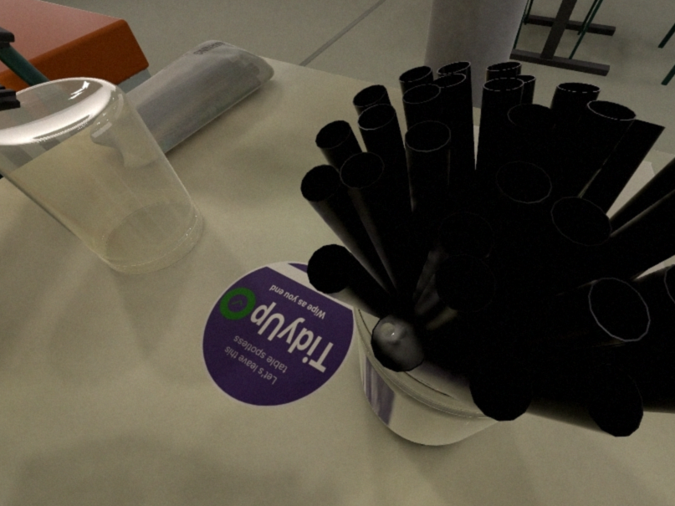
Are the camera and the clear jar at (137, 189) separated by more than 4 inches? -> Yes
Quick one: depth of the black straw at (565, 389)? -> 2.2 inches
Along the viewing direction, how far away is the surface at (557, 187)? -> 2.7 inches
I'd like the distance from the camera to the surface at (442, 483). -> 7.8 inches
